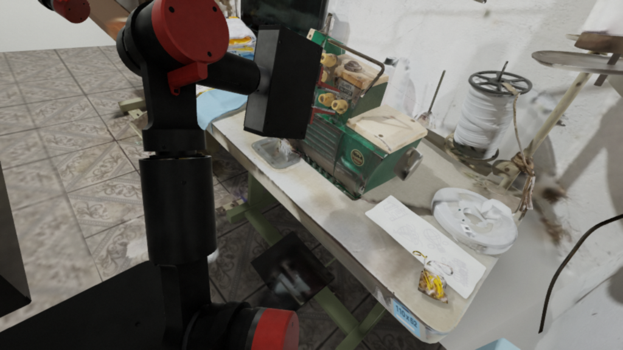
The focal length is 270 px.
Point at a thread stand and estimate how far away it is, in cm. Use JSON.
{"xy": [607, 70], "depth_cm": 26.4}
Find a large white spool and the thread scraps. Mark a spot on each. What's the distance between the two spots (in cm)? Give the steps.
Large white spool: pixel (487, 120), depth ~ 59.7 cm
Thread scraps: pixel (436, 282), depth ~ 43.3 cm
Offset across the image ~ 34.2 cm
Depth offset = 59.7 - 43.3 = 16.4 cm
Total distance = sqrt(offset across the image**2 + depth offset**2) = sqrt(34.2**2 + 16.4**2) = 37.9 cm
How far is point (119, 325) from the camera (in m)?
0.76
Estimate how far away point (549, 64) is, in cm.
30.7
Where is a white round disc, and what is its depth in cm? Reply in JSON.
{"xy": [490, 235], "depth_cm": 53.6}
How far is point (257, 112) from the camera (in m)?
0.37
